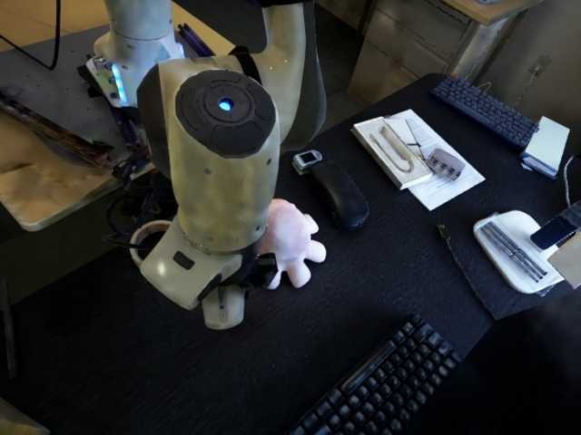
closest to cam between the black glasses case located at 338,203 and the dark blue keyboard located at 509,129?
black glasses case
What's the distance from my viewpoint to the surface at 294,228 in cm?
56.1
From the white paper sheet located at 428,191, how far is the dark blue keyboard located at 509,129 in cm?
38.8
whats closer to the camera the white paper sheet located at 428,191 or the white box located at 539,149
white paper sheet
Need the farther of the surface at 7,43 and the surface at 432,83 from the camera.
surface at 432,83
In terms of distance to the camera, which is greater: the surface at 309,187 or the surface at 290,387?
surface at 309,187
